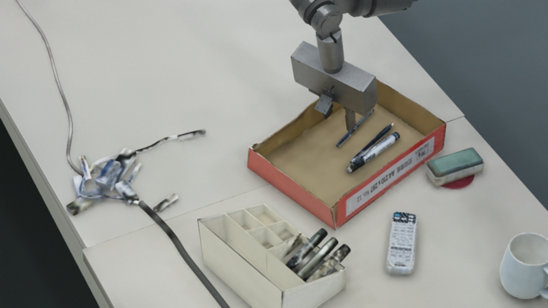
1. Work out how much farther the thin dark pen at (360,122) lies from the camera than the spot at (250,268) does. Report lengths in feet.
1.4
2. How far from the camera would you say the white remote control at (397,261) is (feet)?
8.9
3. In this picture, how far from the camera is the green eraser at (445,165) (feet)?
9.5
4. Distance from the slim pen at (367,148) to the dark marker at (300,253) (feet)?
1.2
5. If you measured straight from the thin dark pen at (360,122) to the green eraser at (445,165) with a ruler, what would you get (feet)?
0.7
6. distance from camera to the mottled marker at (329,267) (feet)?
8.7
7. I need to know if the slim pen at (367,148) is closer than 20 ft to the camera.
Yes
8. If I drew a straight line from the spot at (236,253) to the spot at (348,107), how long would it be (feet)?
1.3
